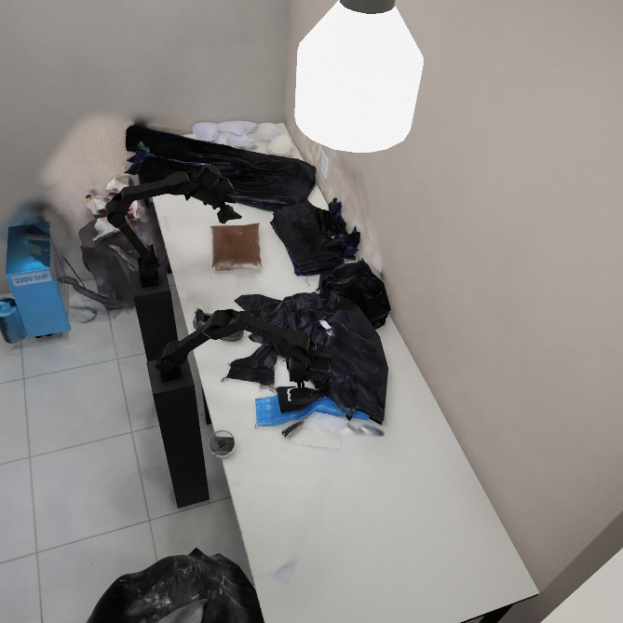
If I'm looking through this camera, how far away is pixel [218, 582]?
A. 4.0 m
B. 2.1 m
B

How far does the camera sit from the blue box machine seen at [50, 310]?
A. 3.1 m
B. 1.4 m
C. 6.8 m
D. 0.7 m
A

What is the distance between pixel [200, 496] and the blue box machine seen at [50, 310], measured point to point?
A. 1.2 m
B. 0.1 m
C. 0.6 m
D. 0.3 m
A

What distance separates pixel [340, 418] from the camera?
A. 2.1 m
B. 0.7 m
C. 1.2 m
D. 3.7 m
A

